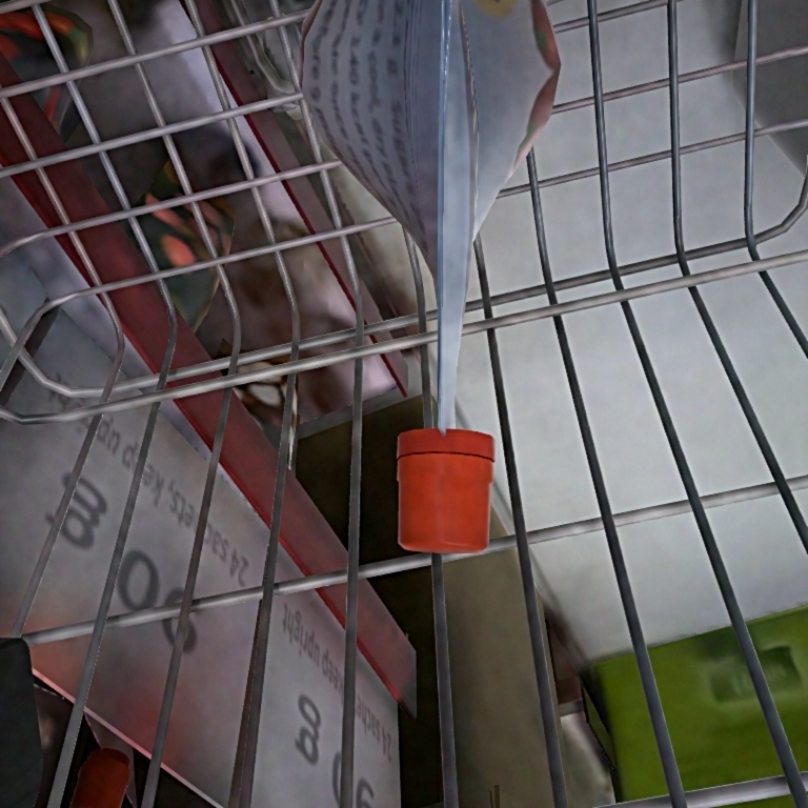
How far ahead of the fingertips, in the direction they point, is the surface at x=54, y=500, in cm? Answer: ~23.7 centimetres
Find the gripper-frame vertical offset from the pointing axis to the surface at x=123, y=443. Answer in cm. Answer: 7.3 centimetres down
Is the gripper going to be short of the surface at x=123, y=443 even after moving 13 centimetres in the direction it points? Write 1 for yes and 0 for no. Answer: 1
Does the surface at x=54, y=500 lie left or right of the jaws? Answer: left
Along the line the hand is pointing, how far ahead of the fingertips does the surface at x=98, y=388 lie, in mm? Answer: ~245 millimetres
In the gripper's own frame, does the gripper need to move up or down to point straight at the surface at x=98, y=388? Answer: down
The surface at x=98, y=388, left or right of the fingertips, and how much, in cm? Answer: 11.4 centimetres left
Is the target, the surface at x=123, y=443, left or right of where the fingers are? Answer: left
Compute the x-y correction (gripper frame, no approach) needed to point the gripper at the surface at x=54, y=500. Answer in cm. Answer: 13.1 centimetres left, 7.7 centimetres down
